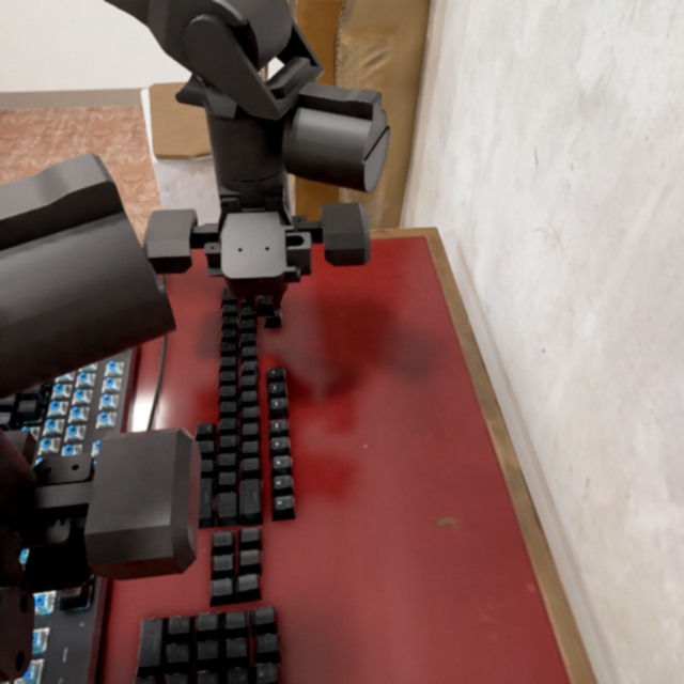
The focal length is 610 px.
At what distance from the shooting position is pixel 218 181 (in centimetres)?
46.5

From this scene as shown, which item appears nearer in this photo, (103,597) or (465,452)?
(103,597)

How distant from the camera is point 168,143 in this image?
5.232ft

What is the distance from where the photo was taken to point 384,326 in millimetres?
625

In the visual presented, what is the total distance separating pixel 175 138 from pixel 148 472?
1.525 meters

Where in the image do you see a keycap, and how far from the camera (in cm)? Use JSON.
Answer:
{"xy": [236, 650], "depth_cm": 40.2}

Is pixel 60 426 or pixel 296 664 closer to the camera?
pixel 296 664

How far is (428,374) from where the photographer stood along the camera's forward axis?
581mm

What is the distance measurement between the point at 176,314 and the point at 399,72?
51.1 centimetres

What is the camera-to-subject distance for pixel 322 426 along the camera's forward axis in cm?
53.7

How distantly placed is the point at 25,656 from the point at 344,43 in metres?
0.765

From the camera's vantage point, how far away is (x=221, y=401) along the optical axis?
1.803 feet

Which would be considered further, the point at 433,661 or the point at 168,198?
the point at 168,198

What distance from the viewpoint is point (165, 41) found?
391 mm

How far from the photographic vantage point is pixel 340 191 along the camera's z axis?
947mm

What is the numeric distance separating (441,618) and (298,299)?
346 millimetres

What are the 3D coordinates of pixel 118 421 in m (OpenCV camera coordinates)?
(-0.188, 0.067, 0.513)

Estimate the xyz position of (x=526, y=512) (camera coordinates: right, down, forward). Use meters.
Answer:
(0.146, 0.135, 0.484)
